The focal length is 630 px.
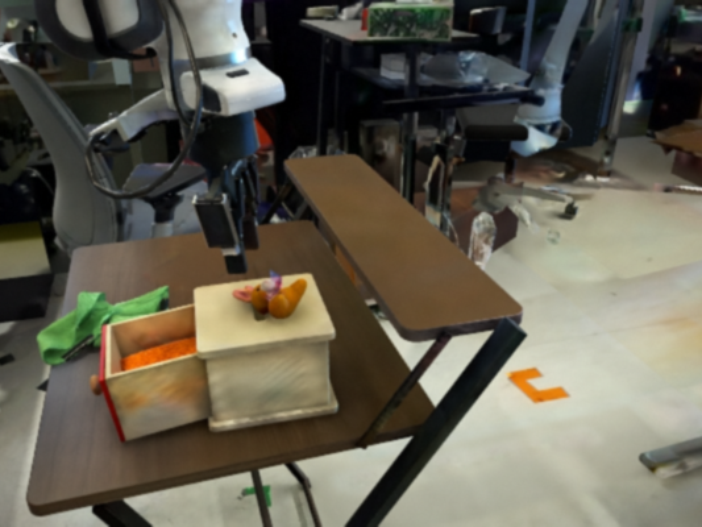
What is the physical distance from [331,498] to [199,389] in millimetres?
933

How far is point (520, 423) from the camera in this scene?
1.767 m

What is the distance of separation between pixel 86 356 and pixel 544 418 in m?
1.337

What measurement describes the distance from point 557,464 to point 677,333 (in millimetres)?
840

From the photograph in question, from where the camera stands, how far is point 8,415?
1776 millimetres

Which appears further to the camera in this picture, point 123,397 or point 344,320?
point 344,320

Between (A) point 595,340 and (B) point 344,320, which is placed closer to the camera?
(B) point 344,320

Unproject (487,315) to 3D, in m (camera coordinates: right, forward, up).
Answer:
(0.150, 0.699, -0.057)

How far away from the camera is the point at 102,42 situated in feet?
1.767

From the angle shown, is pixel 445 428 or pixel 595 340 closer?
pixel 445 428

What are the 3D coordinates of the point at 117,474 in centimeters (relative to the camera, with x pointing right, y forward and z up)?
(-24.4, 65.8, -22.1)

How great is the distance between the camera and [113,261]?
3.622ft

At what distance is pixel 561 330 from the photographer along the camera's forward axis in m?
2.190

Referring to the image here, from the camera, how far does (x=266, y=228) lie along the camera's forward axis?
48.48 inches

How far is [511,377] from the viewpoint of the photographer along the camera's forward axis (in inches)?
76.84

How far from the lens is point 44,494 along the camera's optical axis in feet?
2.080

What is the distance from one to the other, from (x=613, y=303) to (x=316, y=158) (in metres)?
1.575
